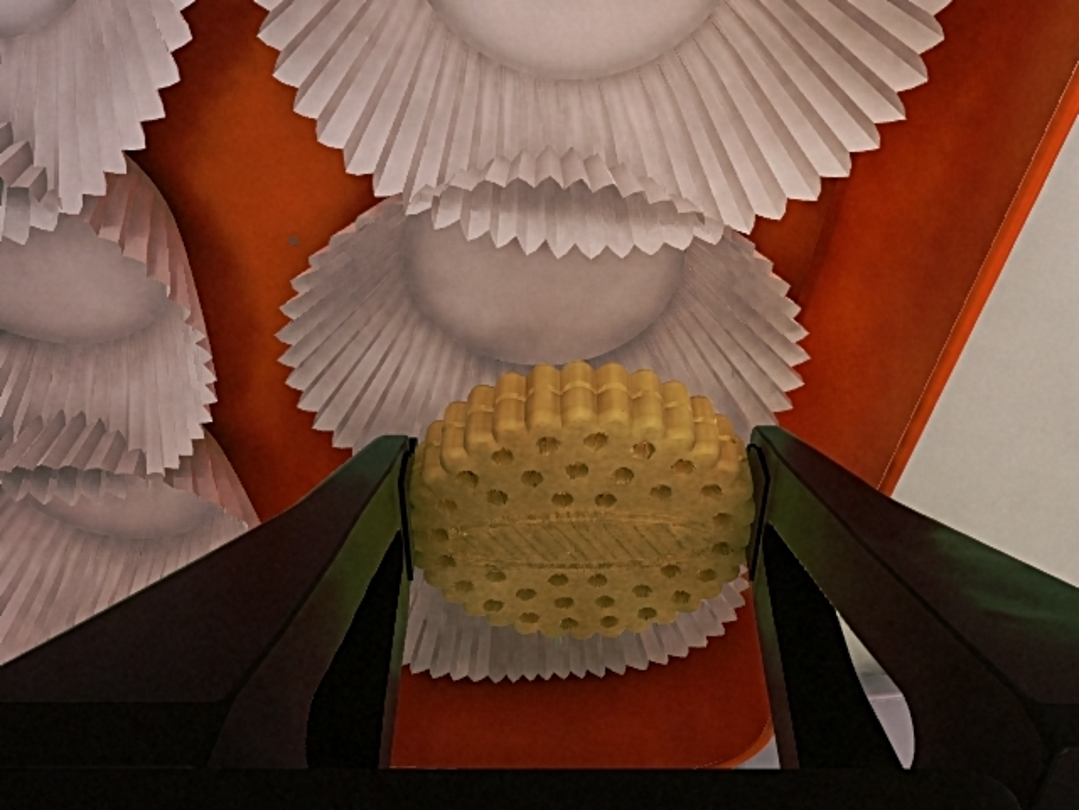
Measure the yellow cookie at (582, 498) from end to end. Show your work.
True size ≈ 4.5 cm
Opposite edges: (411, 510), (753, 488)
Size in the image = √((753 − 411)² + (510 − 488)²) = 343 px
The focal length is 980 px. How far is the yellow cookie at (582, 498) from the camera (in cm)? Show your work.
Depth = focal length × true size ÷ size in the image = 980 × 4.5 ÷ 343 = 12.9 cm
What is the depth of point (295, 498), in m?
0.218
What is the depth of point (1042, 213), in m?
0.171
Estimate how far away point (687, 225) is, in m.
0.134
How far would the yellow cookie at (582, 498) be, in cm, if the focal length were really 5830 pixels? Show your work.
Depth = focal length × true size ÷ size in the image = 5830 × 4.5 ÷ 343 = 76.5 cm
